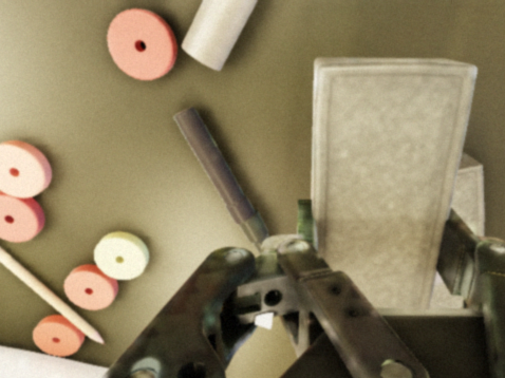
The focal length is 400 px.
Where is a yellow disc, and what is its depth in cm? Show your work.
Position in the image: (127, 263)
Opposite edges: (97, 244), (144, 267)
Apparent span = √((144 - 97)² + (267 - 244)²) = 52 px
Physical span ≈ 3.6 cm
Distance = focal length × physical span / apparent span = 400 × 3.6 / 52 = 27.7 cm
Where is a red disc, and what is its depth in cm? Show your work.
Position in the image: (96, 286)
Opposite edges: (70, 273), (111, 302)
Apparent span = √((111 - 70)² + (302 - 273)²) = 50 px
Physical span ≈ 3.7 cm
Distance = focal length × physical span / apparent span = 400 × 3.7 / 50 = 29.6 cm
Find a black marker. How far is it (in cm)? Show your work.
Position in the image: (238, 204)
Opposite edges: (182, 110), (246, 219)
Apparent span = √((246 - 182)² + (219 - 110)²) = 126 px
Physical span ≈ 8.0 cm
Distance = focal length × physical span / apparent span = 400 × 8.0 / 126 = 25.4 cm
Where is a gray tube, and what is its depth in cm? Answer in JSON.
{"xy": [228, 17], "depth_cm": 20.9}
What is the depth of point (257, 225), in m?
0.28
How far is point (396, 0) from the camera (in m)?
0.23
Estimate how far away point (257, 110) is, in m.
0.26
